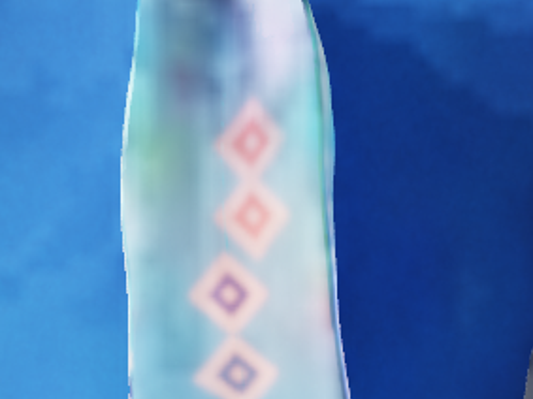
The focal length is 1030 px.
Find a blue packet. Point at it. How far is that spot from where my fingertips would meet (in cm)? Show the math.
Where the fingertips would meet: pixel (260, 391), depth ≈ 11.1 cm
Blue packet: pixel (258, 330), depth ≈ 15.5 cm
Ahead = object depth - fingertip depth = 15.5 - 11.1 = 4.4 cm
Right of the fingertips ≈ 0.4 cm
Down from the fingertips ≈ -0.5 cm
Total distance = √(ahead² + right² + down²) = √(4.4² + 0.4² + (-0.5)²) = 4.4 cm
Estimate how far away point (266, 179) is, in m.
0.151
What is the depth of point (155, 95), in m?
0.149
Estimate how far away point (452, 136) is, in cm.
22.2
